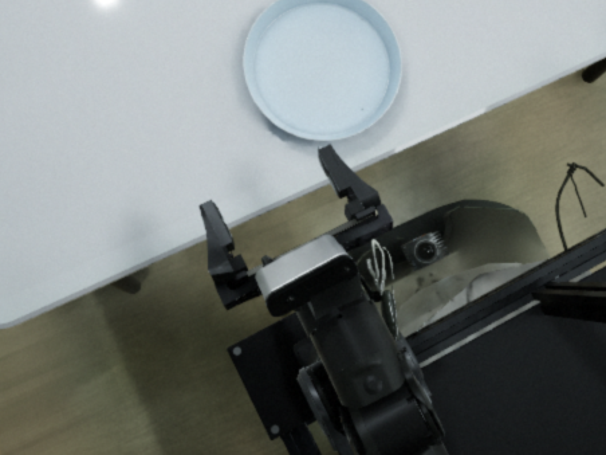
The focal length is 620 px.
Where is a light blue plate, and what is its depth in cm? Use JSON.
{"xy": [346, 87], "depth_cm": 71.4}
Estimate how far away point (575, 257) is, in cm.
77.6
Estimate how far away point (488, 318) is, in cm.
75.7
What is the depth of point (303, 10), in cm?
72.4
